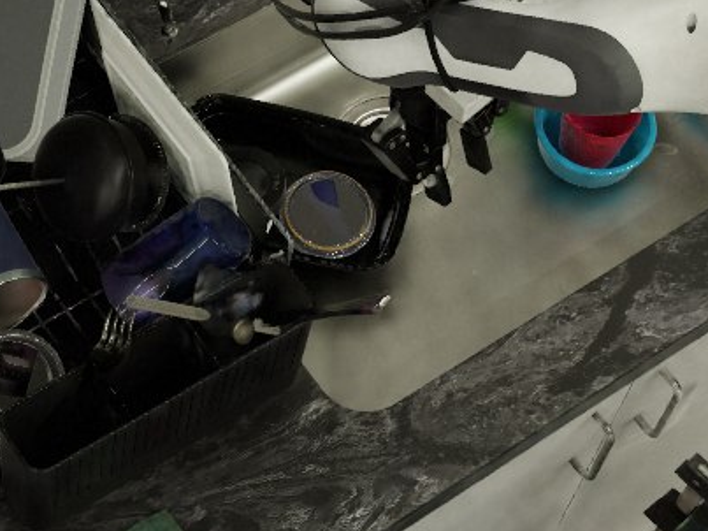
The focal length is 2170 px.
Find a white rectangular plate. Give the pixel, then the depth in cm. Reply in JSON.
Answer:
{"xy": [188, 157], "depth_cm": 166.7}

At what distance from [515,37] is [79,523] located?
0.665m

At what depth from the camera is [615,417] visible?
2012 millimetres

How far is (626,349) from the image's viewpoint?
1.873 meters

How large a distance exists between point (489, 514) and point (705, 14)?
88.7 centimetres

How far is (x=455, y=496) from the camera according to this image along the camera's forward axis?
182.9cm

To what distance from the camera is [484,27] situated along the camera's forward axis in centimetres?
127.8

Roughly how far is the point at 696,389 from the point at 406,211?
1.160 ft

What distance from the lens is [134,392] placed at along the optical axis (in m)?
1.735

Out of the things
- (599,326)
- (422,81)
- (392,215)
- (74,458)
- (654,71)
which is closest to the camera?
(654,71)

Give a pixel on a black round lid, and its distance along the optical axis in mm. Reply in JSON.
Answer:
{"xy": [95, 199], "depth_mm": 1667}

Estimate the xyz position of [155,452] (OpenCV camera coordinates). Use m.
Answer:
(-0.156, 0.147, 1.703)

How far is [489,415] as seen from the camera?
182.7 centimetres

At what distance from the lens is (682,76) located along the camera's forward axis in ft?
4.014

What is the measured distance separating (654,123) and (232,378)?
622mm

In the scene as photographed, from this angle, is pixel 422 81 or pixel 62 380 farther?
pixel 62 380

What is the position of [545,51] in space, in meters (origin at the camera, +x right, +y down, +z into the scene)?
(0.111, -0.124, 1.253)

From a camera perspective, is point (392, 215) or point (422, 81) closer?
point (422, 81)

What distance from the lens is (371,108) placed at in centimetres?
214.2
